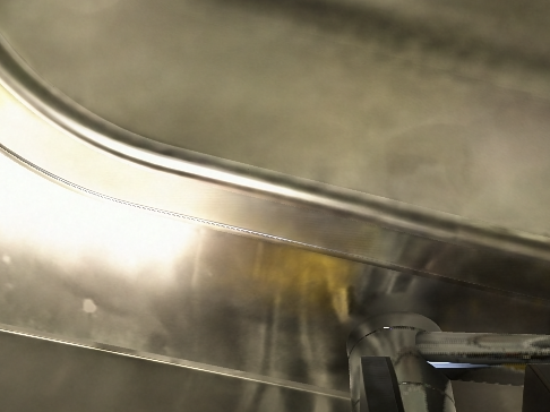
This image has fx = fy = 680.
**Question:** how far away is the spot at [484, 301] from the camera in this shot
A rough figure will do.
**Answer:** approximately 29 cm

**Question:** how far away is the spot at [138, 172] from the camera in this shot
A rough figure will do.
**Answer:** approximately 25 cm

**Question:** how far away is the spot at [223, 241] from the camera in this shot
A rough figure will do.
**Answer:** approximately 28 cm

